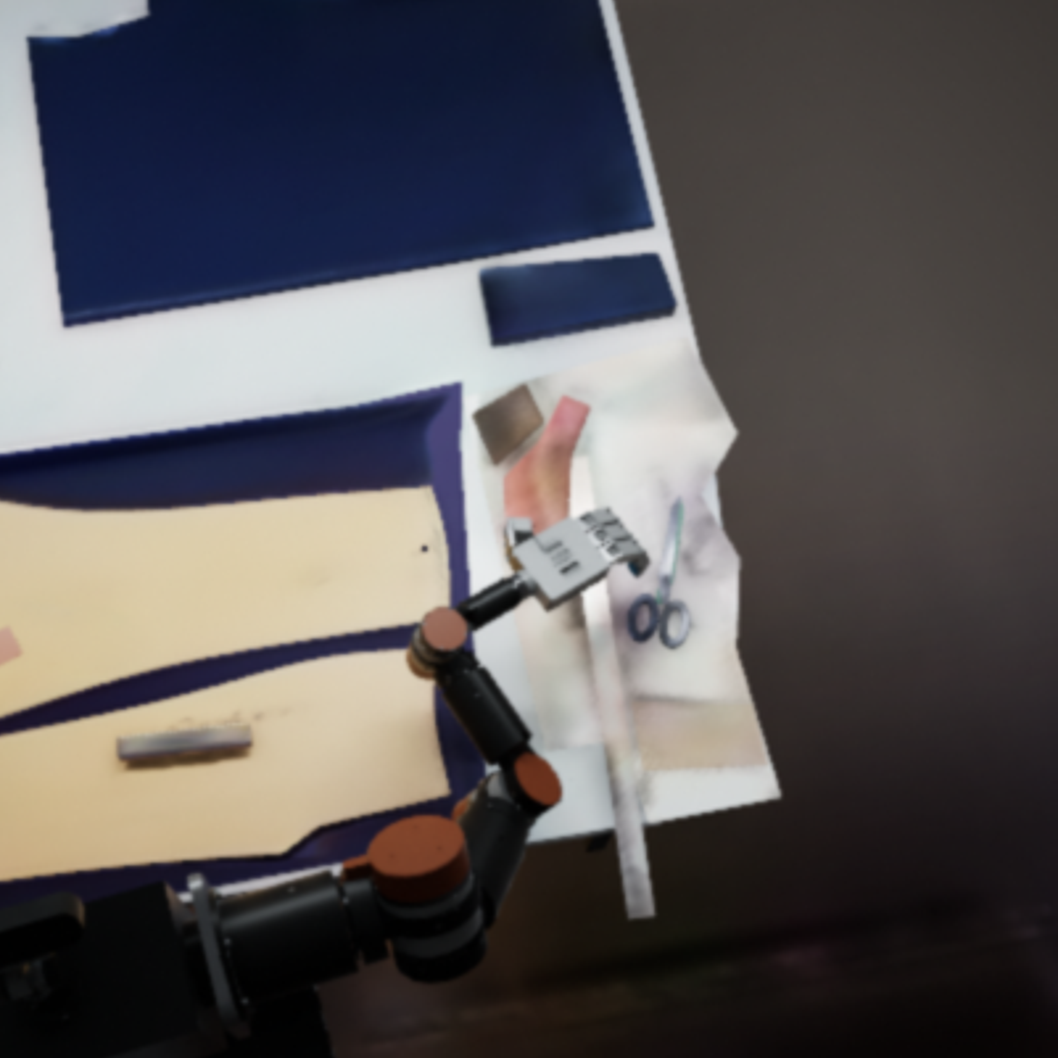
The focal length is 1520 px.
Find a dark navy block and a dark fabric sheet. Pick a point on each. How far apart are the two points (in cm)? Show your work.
Dark navy block: at (623, 291), depth: about 260.1 cm
Dark fabric sheet: at (159, 470), depth: about 247.3 cm
Offset in the image plane: about 83.1 cm
Depth offset = 260.1 - 247.3 = 12.8 cm
Distance = sqrt(offset in the image plane^2 + depth offset^2) = sqrt(83.1^2 + 12.8^2) = 84.1 cm
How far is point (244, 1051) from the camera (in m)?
2.632
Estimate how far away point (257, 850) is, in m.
2.254
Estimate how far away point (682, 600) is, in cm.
244.4
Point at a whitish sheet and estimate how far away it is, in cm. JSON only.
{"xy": [666, 418], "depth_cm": 255.7}
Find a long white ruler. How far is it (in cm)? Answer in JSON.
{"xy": [605, 684], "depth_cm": 238.4}
